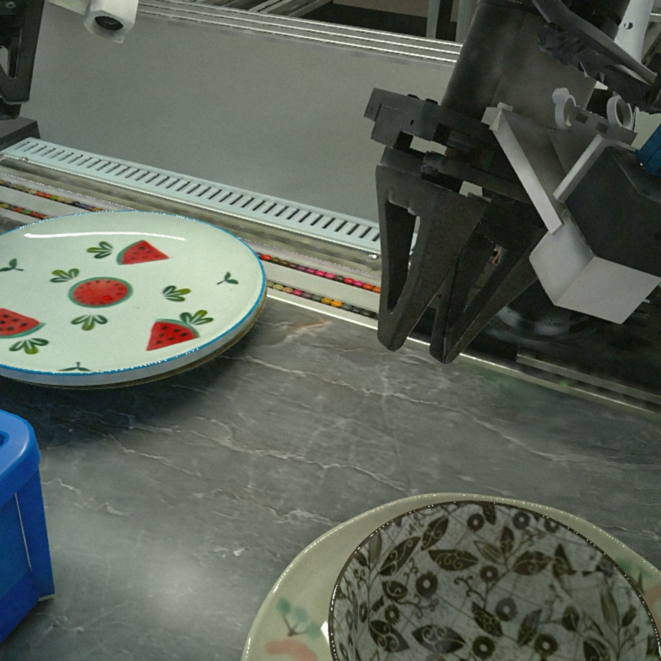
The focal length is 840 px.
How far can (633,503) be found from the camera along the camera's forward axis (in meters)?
0.435

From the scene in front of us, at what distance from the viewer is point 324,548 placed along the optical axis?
38.0 centimetres

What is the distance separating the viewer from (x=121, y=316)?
528 mm

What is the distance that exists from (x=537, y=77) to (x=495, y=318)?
226mm

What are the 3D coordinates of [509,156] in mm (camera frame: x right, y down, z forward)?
(65, -63, 304)

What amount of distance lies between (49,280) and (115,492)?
7.41 inches

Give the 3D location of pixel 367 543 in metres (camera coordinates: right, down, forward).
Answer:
(0.015, 0.084, 0.329)

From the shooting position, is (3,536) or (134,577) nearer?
(3,536)

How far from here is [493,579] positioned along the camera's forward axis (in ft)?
1.157

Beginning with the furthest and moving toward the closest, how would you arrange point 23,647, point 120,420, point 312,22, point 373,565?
point 312,22
point 120,420
point 23,647
point 373,565

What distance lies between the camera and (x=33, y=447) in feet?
1.072

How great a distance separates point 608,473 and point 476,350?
0.124m

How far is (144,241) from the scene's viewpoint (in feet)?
2.002

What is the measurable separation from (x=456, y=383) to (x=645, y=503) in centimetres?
13.0

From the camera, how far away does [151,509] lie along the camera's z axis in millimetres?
429

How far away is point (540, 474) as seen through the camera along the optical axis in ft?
1.479

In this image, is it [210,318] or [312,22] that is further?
[312,22]
